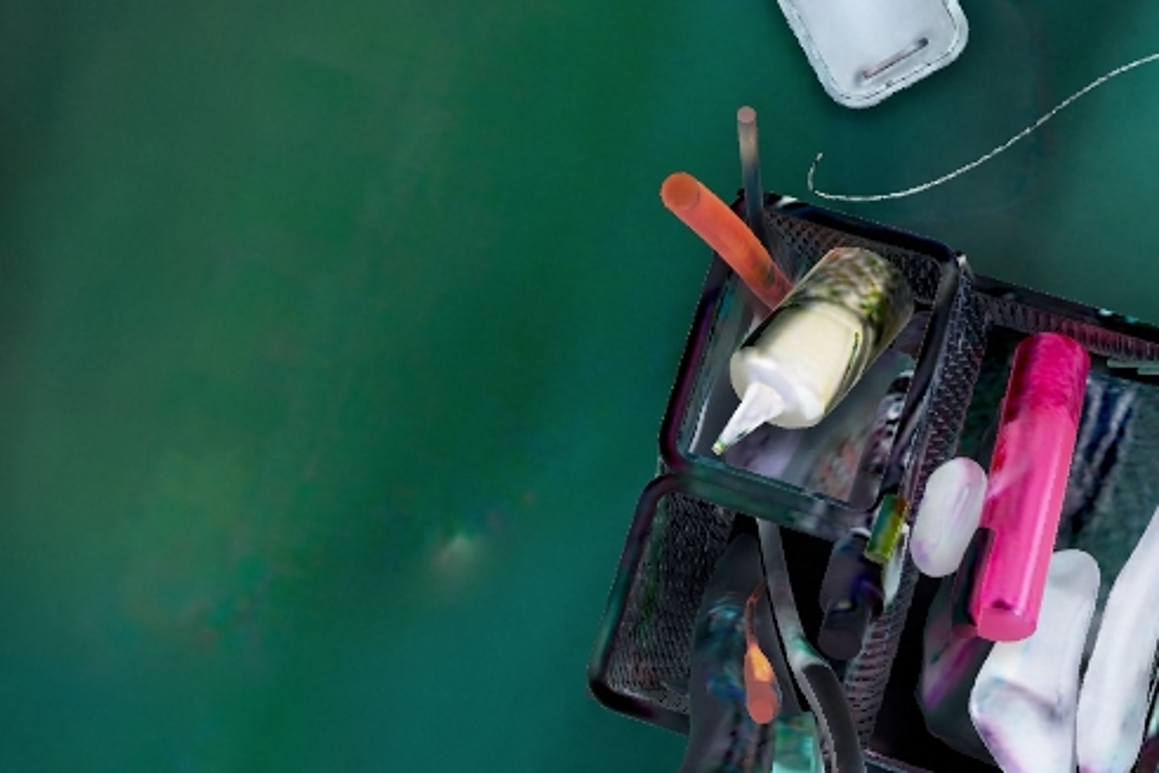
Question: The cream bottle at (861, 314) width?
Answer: 0.8 inches.

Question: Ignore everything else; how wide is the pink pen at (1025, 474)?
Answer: 0.6 inches.

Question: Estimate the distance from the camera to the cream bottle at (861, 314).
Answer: 19.5 inches.

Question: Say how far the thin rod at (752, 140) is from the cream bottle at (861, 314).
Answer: 2.3 inches.

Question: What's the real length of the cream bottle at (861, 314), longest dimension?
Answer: 2.1 inches.

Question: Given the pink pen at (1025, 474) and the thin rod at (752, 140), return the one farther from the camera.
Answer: The pink pen.

